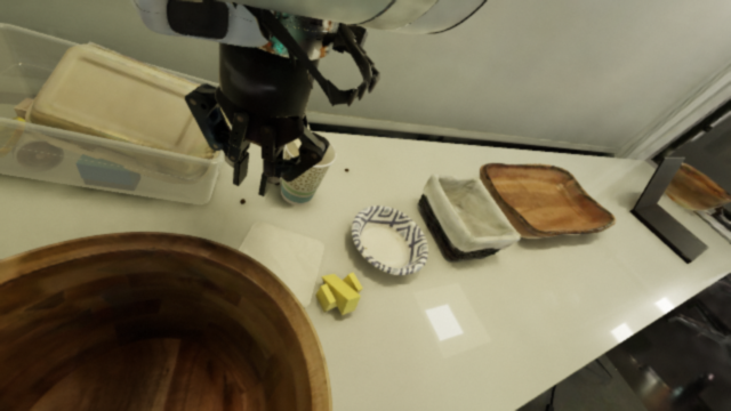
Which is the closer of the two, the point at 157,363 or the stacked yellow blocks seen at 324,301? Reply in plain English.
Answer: The closer one is the point at 157,363.
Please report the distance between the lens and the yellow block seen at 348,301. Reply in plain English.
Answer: Maybe 0.424 meters.
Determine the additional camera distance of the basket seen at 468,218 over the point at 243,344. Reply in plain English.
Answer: Just about 0.377 meters.
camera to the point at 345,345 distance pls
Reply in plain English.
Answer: 0.424 meters or so.
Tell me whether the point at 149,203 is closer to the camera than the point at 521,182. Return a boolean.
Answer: True
